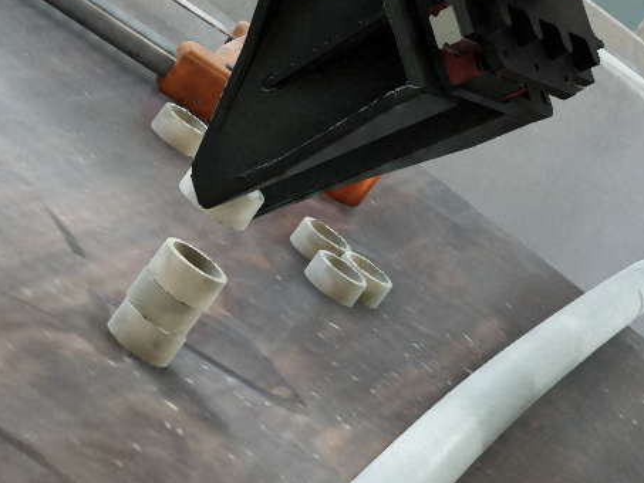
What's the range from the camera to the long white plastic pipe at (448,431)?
0.906 m
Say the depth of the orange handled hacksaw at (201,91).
1.161 m
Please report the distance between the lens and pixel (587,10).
1.770 m
